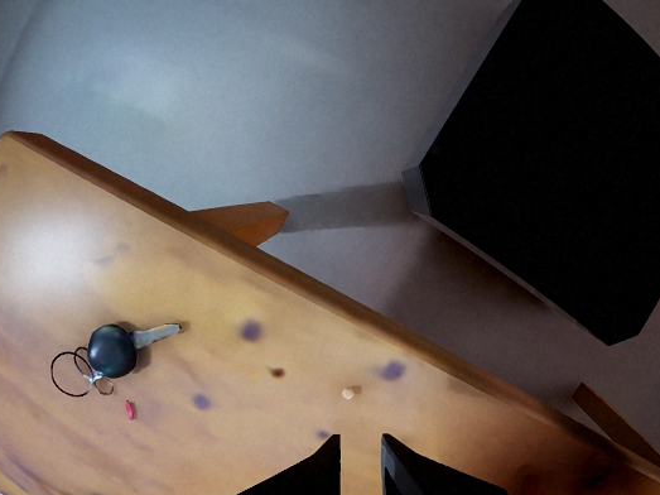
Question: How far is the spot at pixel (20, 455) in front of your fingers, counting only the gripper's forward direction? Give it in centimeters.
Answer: 5.6 cm

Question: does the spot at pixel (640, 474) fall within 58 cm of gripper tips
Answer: yes

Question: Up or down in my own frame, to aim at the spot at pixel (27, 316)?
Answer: up

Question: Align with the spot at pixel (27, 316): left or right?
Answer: left

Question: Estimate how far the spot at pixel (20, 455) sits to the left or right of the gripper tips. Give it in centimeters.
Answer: left: 26.6 cm

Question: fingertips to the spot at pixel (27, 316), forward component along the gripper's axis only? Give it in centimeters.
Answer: 5.2 cm

